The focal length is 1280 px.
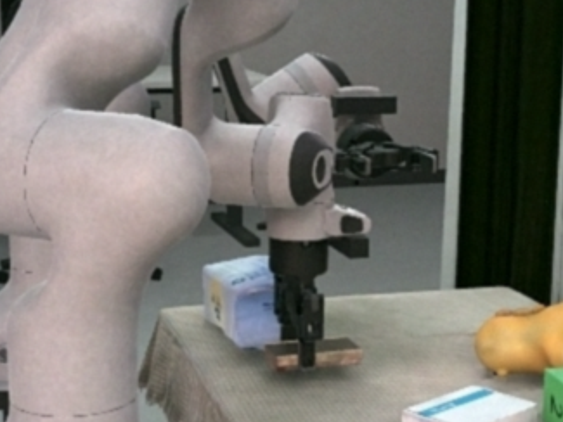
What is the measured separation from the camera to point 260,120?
6.013 feet

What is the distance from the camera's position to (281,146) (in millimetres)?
1457

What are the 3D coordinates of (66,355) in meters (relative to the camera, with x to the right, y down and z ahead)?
(-0.175, 0.118, 1.045)

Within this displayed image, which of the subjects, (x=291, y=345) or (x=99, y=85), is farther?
(x=291, y=345)

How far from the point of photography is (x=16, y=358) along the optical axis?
1065 millimetres

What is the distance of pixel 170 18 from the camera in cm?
109.5

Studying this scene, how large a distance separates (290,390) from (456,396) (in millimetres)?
220

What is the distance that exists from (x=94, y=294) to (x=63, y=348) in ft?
0.18

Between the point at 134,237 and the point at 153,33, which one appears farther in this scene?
the point at 153,33

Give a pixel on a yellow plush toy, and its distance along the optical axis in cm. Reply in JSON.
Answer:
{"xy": [550, 345], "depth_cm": 158.4}

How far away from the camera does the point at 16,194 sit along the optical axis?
1.03 meters

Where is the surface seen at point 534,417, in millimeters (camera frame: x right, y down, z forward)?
(293, 240, 1469)

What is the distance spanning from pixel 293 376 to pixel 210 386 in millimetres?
112

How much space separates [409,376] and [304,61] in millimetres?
503

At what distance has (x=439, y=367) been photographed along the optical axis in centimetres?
168.1

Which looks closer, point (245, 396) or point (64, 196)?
point (64, 196)

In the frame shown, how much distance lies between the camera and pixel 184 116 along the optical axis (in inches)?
57.31

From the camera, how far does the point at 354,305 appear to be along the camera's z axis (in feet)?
6.51

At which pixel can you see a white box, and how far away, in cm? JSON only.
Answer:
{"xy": [473, 409], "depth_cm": 144.9}
